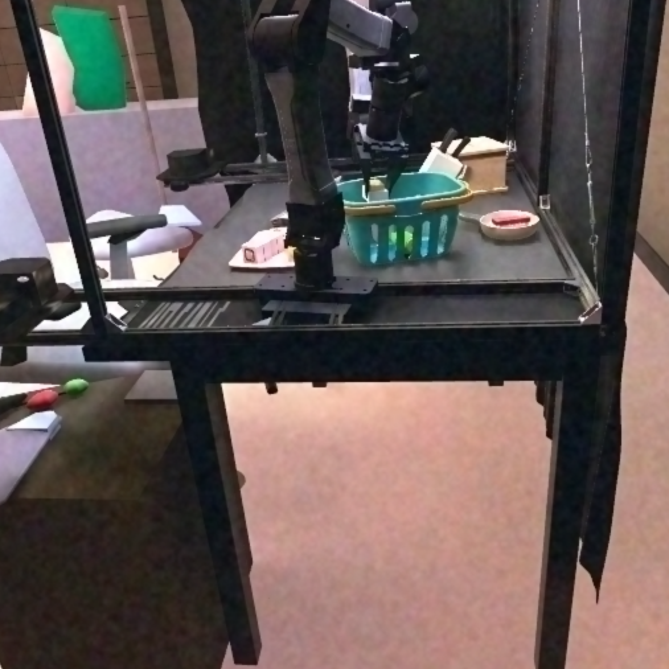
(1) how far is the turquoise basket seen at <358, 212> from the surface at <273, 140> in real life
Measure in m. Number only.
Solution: 1.03
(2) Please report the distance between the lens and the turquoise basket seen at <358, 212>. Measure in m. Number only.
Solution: 1.18
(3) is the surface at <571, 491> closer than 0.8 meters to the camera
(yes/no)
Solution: no
